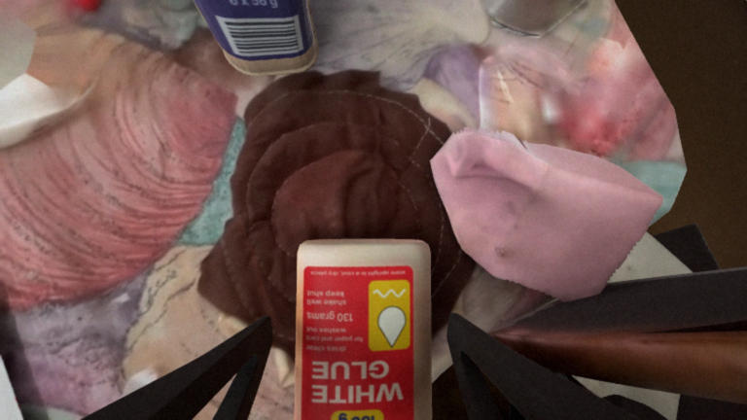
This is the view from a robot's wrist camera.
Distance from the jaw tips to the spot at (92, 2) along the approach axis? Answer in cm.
8.5 cm
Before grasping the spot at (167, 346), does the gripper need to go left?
yes
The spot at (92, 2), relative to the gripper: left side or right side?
left
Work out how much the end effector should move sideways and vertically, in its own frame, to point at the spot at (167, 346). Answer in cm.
10.1 cm left / 2.2 cm down
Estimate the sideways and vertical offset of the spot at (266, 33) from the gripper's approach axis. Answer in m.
0.047 m left / 0.133 m up
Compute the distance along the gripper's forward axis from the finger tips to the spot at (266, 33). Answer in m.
0.057 m
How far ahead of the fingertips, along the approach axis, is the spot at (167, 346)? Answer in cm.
1.2 cm
